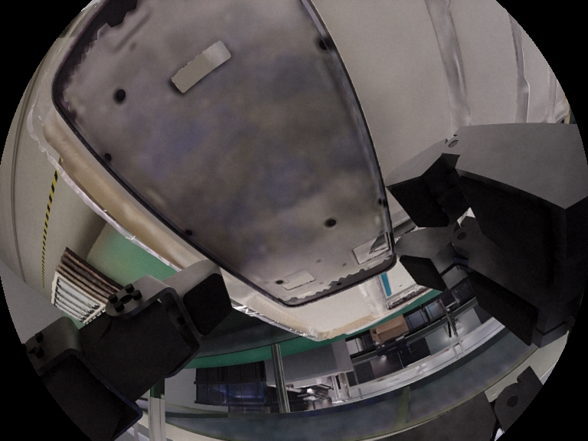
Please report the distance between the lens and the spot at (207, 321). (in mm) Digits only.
73
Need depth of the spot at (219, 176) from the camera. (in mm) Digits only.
59
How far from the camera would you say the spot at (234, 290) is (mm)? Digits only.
142
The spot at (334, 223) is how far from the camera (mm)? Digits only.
81
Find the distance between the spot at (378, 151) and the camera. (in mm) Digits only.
91
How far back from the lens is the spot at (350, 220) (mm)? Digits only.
81
